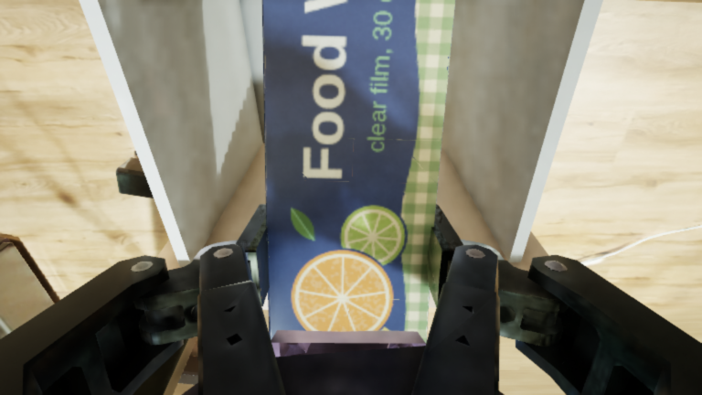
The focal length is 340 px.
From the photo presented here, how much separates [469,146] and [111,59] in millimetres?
287

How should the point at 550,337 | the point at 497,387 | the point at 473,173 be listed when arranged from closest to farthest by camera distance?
the point at 497,387 → the point at 550,337 → the point at 473,173

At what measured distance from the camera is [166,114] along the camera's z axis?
0.224 meters

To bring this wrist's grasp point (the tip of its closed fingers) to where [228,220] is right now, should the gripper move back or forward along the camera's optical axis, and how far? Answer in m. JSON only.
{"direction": "forward", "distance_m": 0.162}

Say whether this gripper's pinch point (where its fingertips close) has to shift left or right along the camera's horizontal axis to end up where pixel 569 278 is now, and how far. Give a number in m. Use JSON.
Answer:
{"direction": "right", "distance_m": 0.053}

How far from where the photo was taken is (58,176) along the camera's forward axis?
3.180 ft

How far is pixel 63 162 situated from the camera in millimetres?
947

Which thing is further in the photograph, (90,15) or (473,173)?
(473,173)

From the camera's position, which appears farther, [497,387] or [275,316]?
[275,316]

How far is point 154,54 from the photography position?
21.1cm

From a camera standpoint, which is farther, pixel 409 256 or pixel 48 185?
pixel 48 185

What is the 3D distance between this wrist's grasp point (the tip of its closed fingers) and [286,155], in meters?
0.046

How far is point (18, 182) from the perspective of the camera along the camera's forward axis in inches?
38.59

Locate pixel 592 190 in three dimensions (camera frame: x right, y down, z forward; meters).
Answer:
(0.703, -0.020, 0.991)

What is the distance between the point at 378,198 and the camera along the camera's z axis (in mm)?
113

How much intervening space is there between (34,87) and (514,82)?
1.096 metres

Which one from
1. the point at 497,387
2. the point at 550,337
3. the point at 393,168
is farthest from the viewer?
the point at 393,168

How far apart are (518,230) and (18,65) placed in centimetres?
112.9

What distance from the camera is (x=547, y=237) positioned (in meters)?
1.081

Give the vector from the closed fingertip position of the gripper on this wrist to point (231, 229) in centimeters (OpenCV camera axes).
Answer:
(-10.2, 1.7, 15.0)

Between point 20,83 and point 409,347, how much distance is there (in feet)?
3.828

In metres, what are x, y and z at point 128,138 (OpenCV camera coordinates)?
(-0.594, -0.157, 0.910)

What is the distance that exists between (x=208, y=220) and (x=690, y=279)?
5.208ft

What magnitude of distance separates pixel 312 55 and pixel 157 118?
0.508ft

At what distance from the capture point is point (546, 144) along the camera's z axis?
20.3 centimetres

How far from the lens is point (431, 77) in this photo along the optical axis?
10.5cm

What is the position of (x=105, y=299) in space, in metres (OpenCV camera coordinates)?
(-0.054, 0.023, 0.075)
